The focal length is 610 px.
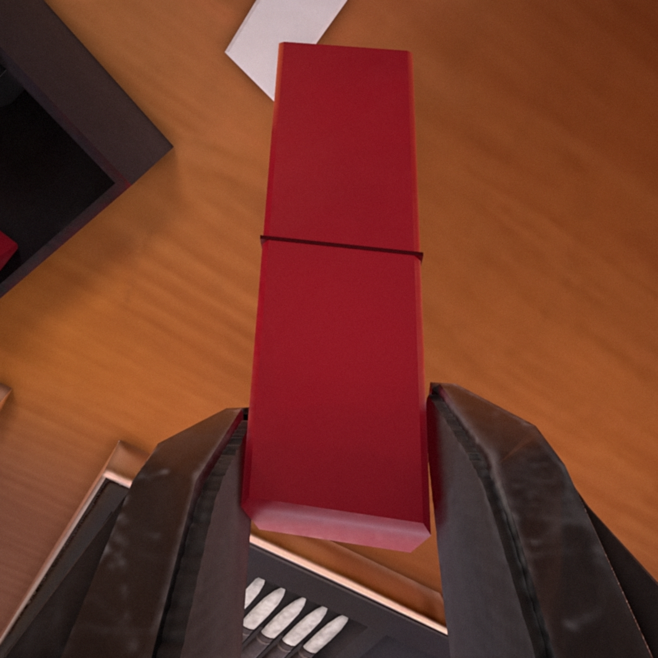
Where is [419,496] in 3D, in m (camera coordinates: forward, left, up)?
(0.068, -0.010, -0.019)

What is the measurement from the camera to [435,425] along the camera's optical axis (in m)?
0.075

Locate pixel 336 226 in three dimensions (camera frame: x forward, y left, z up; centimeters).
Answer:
(8.4, -0.1, 1.4)

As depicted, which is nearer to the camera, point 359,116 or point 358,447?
point 358,447

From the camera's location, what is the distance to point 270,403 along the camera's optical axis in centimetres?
7.3

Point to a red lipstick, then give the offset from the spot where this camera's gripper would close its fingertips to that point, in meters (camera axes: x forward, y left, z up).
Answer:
[361, 170], offset (0.001, -0.003, 0.035)

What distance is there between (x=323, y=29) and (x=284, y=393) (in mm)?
126

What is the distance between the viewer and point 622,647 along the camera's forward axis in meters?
0.039

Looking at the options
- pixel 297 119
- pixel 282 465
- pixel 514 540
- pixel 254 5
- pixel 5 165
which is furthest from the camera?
pixel 5 165

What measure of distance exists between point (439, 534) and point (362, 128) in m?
0.059

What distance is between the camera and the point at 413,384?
0.074 meters

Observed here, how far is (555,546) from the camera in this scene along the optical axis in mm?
46

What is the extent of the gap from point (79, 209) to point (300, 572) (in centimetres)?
17.7

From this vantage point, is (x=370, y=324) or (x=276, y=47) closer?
(x=370, y=324)

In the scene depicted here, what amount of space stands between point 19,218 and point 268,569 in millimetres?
176

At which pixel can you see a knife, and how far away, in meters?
[319, 639], 0.302 meters

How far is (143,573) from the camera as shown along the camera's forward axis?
0.047 meters

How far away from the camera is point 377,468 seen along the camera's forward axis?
69mm

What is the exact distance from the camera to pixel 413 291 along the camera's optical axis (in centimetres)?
7.9
